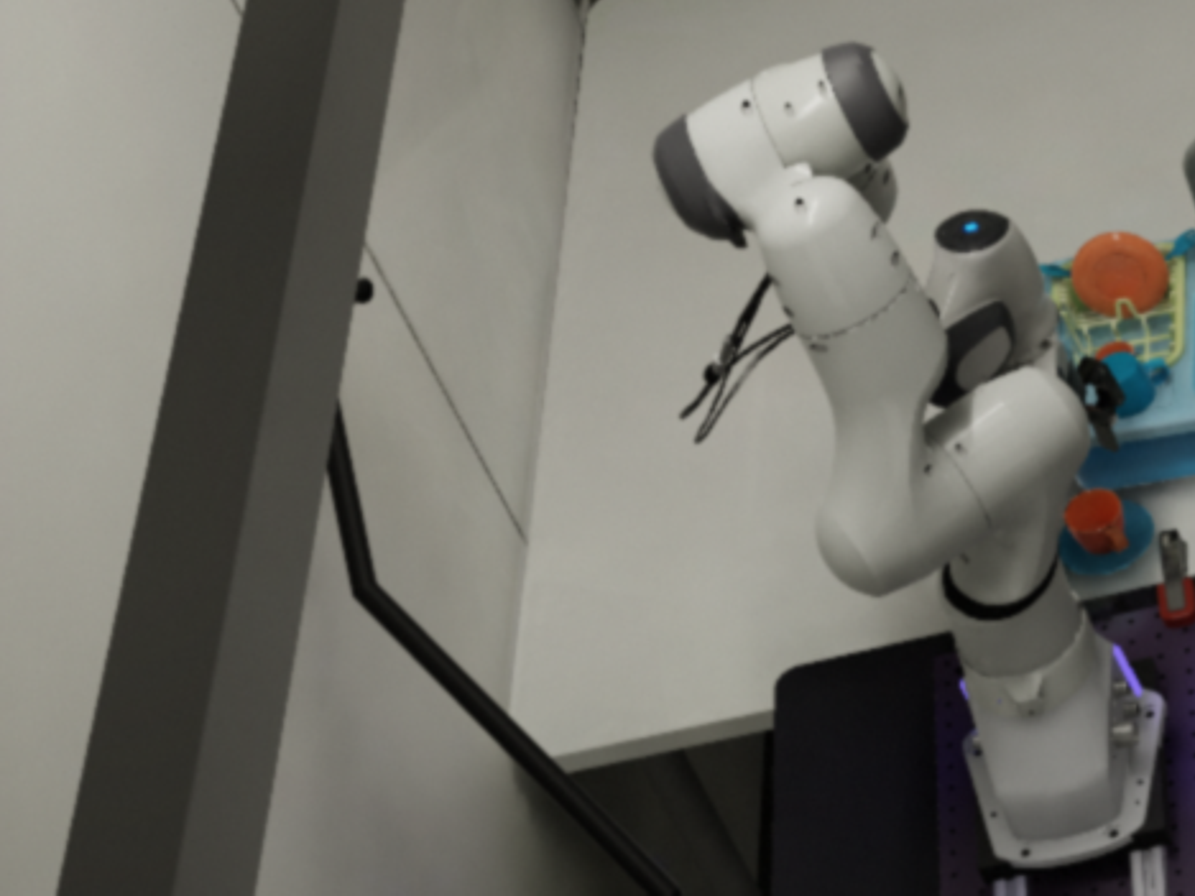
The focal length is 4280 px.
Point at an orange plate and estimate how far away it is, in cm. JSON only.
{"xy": [1099, 282], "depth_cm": 432.4}
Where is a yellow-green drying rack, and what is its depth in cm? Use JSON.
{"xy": [1060, 289], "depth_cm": 434.1}
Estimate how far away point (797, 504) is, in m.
4.405
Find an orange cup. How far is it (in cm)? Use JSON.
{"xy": [1106, 516], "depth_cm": 421.9}
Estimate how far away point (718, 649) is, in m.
4.290
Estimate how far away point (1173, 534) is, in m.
3.971
